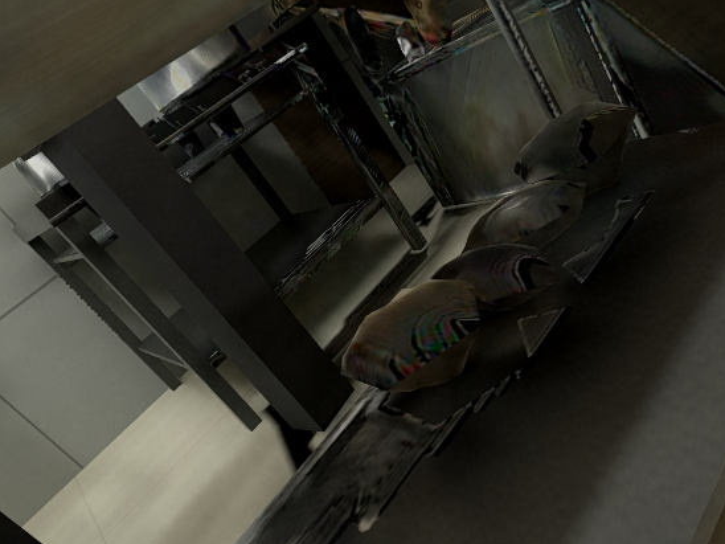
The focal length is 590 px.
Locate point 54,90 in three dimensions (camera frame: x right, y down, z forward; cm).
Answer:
(-28.2, -16.7, 56.7)

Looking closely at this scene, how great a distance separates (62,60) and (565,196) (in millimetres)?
811

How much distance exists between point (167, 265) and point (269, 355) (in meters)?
0.305

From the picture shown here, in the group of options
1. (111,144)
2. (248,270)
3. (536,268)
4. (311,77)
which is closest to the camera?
(536,268)

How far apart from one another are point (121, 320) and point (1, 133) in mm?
1779

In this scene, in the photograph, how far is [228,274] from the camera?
136.3 centimetres

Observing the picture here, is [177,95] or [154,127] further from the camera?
[177,95]

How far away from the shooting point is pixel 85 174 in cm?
124.0

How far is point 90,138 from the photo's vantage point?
121.1 cm

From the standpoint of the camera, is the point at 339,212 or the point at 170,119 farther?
the point at 339,212

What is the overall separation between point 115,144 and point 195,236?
240 mm

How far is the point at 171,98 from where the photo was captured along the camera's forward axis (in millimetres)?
1706

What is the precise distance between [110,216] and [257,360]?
449 millimetres

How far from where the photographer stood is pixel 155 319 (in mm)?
1569

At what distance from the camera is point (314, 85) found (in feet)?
5.995

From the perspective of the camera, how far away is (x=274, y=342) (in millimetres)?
1417

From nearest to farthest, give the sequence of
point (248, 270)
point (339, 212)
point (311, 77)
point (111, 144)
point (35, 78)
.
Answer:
point (35, 78)
point (111, 144)
point (248, 270)
point (311, 77)
point (339, 212)

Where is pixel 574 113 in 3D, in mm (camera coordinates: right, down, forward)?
(417, -311, 1139)

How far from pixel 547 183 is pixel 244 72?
3.303 ft

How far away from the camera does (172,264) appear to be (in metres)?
1.300

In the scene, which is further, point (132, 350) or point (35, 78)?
point (132, 350)

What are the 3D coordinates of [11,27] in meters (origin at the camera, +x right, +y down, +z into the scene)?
(-0.186, -0.130, 0.329)

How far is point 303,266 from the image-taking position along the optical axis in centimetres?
188.8
